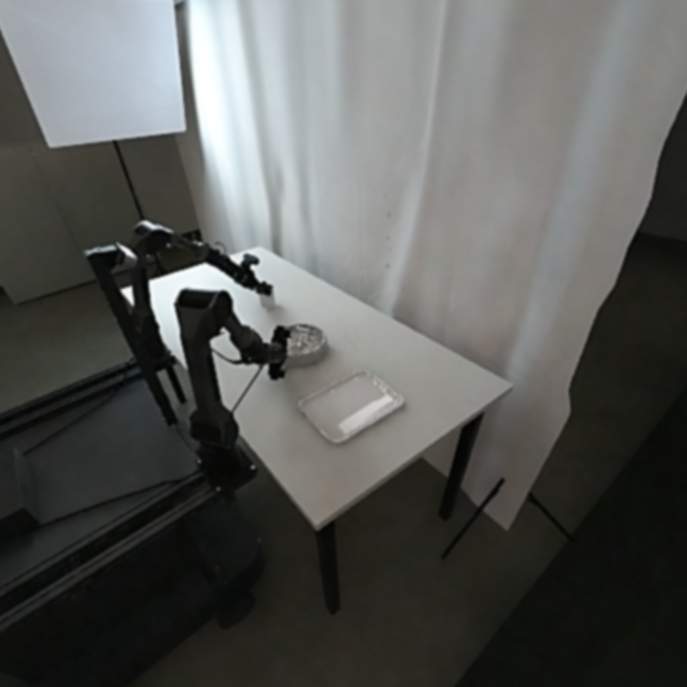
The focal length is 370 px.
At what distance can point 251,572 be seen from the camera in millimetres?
1193

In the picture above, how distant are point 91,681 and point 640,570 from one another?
6.043 ft

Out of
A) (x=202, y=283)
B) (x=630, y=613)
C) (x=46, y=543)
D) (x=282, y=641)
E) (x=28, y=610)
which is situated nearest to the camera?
(x=28, y=610)

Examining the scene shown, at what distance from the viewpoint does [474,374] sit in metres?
1.153

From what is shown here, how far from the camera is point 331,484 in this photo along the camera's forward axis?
0.828 meters

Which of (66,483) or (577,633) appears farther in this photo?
(577,633)

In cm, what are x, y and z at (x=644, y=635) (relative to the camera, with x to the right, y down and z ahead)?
(97.4, 98.0, 119.3)

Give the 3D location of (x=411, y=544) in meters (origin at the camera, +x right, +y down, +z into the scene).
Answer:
(0.264, 0.843, 1.428)

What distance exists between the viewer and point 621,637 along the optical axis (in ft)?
3.896

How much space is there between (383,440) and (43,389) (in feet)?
8.095

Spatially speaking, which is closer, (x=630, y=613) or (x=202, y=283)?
(x=630, y=613)

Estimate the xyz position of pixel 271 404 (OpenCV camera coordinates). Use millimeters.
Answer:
(-220, 204, 1050)

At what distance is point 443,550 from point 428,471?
374mm

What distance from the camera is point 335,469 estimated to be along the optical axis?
86.3 cm

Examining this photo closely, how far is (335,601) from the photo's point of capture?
1.164 metres

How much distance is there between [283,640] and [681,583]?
4.665 ft

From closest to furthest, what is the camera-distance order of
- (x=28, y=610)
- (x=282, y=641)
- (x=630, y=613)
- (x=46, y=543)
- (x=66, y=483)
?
(x=28, y=610), (x=46, y=543), (x=66, y=483), (x=282, y=641), (x=630, y=613)

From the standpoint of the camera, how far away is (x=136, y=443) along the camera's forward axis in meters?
0.954

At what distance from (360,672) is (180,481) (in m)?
0.891

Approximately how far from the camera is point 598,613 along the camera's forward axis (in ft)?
4.071

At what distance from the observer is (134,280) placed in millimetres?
1087

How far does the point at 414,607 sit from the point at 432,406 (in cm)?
79.4

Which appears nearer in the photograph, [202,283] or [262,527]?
[262,527]
